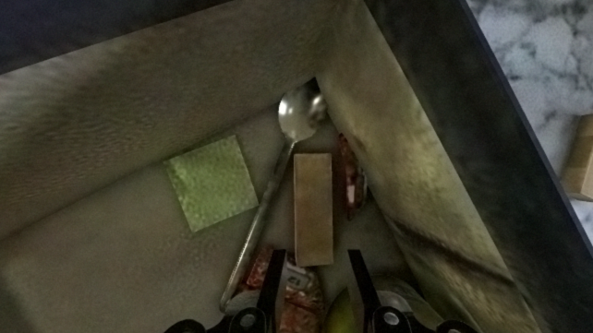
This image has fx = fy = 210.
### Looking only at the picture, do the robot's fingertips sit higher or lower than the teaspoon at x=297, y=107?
lower

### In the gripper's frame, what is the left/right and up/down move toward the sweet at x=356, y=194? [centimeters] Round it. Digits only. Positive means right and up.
[3, 3]

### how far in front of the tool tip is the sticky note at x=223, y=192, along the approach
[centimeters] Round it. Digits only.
3

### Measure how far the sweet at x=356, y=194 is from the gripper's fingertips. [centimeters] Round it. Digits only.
6

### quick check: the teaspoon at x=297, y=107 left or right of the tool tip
left

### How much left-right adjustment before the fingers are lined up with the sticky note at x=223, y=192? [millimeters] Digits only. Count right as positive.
-62

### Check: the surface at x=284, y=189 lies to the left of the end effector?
yes

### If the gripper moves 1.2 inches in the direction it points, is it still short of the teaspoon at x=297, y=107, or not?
yes

